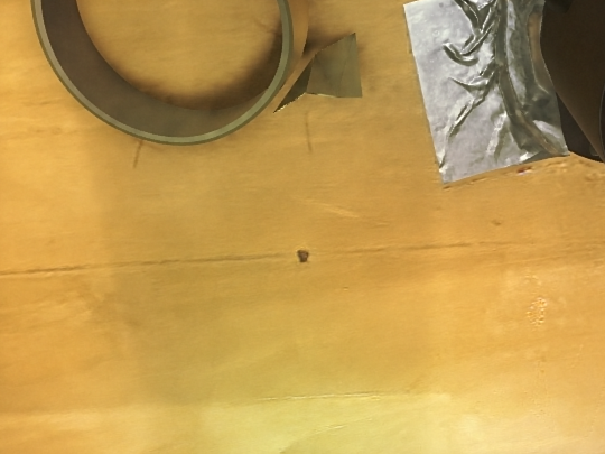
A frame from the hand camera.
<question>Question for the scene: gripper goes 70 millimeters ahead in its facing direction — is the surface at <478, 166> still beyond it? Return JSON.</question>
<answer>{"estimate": true}</answer>
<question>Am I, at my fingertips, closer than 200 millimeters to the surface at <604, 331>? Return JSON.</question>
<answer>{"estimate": false}</answer>
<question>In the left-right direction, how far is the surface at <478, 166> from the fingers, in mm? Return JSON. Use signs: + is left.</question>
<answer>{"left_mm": -55}</answer>
